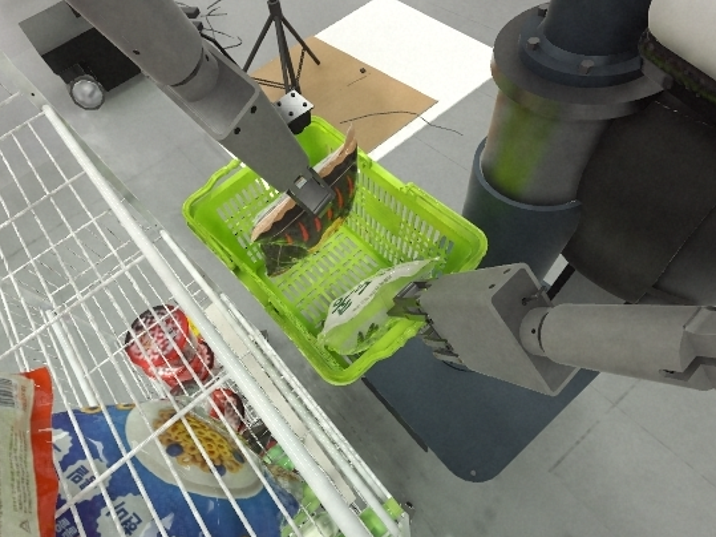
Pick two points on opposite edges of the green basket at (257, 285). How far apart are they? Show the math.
Real span ≈ 25.1 cm
Edge pixels: (259, 302), (398, 179)
Apparent span = √((398 − 259)² + (302 − 179)²) = 186 px
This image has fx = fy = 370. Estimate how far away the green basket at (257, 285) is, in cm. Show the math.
Distance = focal length × real span / apparent span = 370 × 25.1 / 186 = 49.9 cm
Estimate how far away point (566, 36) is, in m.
0.31
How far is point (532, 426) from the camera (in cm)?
84.4
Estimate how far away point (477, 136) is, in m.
1.59
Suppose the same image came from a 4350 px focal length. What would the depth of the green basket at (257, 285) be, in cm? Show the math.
Distance = focal length × real span / apparent span = 4350 × 25.1 / 186 = 587.0 cm
